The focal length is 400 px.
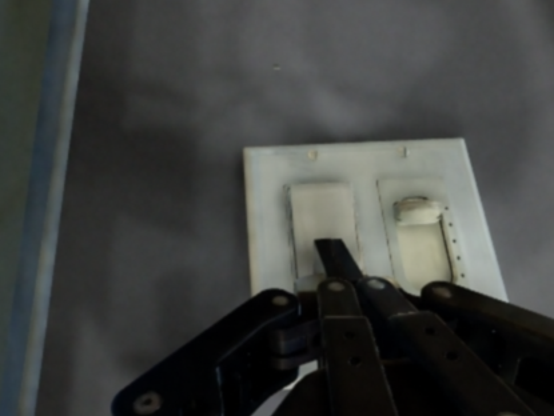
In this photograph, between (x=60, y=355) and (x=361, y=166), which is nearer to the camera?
(x=60, y=355)

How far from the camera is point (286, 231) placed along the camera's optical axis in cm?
18.6

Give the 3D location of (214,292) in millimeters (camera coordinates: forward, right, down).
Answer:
(179, -28, 38)

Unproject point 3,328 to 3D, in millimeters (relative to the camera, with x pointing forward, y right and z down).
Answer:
(133, -93, 41)

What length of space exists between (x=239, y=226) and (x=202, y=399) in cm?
11.3

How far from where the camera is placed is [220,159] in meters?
0.203

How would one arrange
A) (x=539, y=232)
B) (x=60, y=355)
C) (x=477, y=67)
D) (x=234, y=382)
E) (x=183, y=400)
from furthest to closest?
1. (x=477, y=67)
2. (x=539, y=232)
3. (x=60, y=355)
4. (x=234, y=382)
5. (x=183, y=400)

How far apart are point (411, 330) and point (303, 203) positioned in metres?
0.098

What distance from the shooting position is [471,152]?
21.3 centimetres

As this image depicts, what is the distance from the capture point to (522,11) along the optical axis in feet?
0.822

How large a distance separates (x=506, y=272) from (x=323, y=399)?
14.3 cm

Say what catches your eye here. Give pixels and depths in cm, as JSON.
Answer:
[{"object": "slider switch", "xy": [401, 212], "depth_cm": 18.7}]

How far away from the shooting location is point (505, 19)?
247 millimetres

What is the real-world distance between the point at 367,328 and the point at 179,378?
45 mm

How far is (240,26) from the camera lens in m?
0.234

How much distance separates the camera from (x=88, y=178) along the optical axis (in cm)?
19.5

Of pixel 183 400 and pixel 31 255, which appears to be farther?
pixel 31 255

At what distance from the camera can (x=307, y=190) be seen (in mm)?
189
